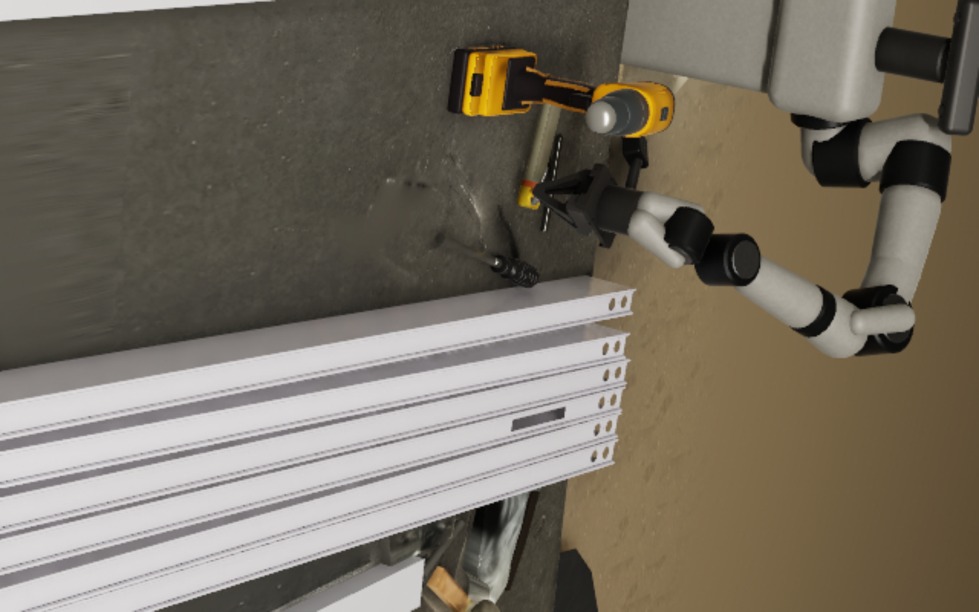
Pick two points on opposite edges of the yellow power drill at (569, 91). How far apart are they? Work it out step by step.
Real span ≈ 26.5 cm
Endpoints: (451, 75), (674, 107)
Apparent span = √((674 - 451)² + (107 - 75)²) = 225 px
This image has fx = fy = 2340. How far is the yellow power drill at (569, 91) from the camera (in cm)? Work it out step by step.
Distance from the camera = focal length × real span / apparent span = 2340 × 26.5 / 225 = 275.6 cm
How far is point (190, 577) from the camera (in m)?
2.416
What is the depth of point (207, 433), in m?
2.382
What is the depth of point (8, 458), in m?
2.128
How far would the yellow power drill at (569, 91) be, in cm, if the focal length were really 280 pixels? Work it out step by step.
Distance from the camera = focal length × real span / apparent span = 280 × 26.5 / 225 = 33.0 cm
